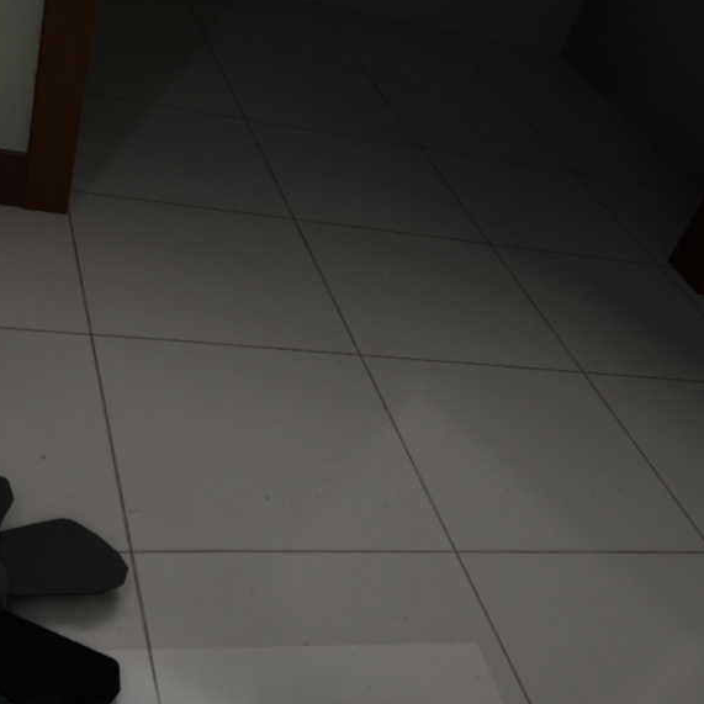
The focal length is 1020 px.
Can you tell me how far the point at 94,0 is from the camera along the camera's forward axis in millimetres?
1460

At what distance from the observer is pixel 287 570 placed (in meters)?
1.13

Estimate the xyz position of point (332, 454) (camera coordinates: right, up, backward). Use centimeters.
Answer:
(-2.7, -13.7, -133.6)

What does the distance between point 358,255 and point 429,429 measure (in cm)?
47.5

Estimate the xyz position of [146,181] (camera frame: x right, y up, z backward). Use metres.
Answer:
(-0.363, 0.292, -1.810)

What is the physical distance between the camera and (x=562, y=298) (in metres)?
1.93

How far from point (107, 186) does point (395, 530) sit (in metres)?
0.85

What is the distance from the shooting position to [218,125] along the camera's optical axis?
2108 millimetres

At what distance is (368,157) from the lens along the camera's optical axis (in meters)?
2.21

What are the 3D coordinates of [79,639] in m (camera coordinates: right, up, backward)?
(-0.270, -0.284, -0.964)

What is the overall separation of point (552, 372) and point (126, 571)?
90.1 centimetres

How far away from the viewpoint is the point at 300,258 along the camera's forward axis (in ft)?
5.75

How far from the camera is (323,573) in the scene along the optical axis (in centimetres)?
114.7

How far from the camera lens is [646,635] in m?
1.23

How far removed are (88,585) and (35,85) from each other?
83.7 centimetres

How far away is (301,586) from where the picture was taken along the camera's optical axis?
112.0cm
